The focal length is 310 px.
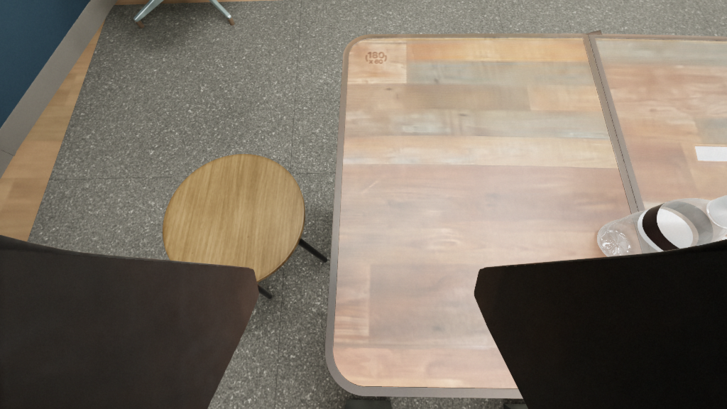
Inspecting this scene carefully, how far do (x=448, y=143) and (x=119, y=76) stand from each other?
1.67m

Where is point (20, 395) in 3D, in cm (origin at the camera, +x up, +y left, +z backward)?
(-2.1, 3.9, -3.5)

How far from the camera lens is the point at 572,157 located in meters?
0.49

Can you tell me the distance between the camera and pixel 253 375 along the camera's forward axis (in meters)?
1.02

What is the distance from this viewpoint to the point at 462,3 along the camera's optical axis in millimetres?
1572

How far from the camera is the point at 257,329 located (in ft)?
3.50

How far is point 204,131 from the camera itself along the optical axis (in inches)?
52.67

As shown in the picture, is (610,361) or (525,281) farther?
(525,281)

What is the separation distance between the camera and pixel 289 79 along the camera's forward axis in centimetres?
142.6

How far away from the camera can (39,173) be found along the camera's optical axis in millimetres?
1286

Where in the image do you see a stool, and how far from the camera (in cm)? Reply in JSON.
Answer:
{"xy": [243, 201], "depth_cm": 75.1}

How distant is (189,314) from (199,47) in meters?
1.80

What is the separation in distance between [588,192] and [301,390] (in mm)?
987

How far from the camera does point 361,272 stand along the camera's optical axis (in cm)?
43.8

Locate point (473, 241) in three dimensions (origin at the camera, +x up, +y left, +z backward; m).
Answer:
(-0.055, -0.162, -0.450)

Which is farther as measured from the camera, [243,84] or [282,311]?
[243,84]

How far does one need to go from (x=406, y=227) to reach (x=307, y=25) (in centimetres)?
146.2

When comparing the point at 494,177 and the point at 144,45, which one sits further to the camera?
the point at 144,45
